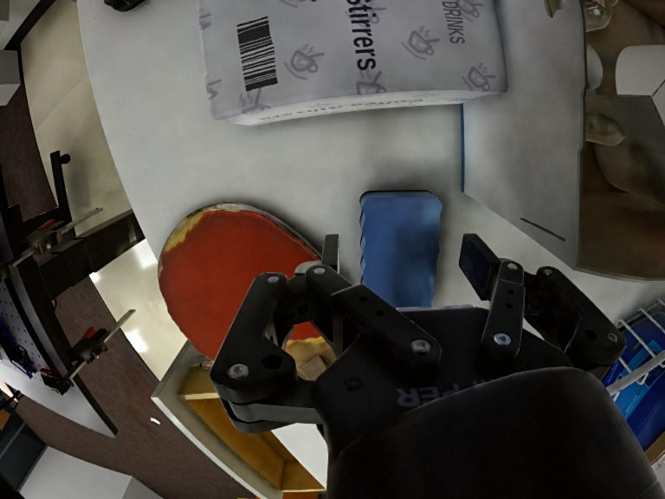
Q: What's the approach distance from the fingertips to the spot at column 394, row 151? Answer in cm.
A: 4.0 centimeters
Q: Does the spot at column 363, row 263 lie left or right of the jaws?
A: left
Q: Which way should I jog the tool to line it up with the spot at column 230, row 152, left or right?
A: left
Q: To center the spot at column 394, row 151 on the gripper's axis, what sideways and vertical motion is required? Answer in cm.
A: left: 0.0 centimeters, up: 4.9 centimeters
Q: Work out whether, in its camera frame, the gripper shifts up or down to point straight at the spot at column 363, row 263.
A: down
